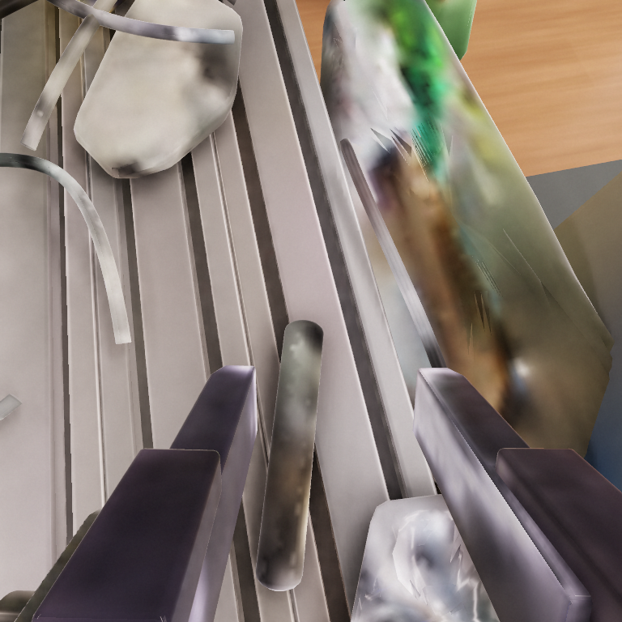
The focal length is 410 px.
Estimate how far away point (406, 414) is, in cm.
15.9
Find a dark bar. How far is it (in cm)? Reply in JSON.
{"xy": [292, 413], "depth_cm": 14.2}
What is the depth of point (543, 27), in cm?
122.6
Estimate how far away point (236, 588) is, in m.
0.14
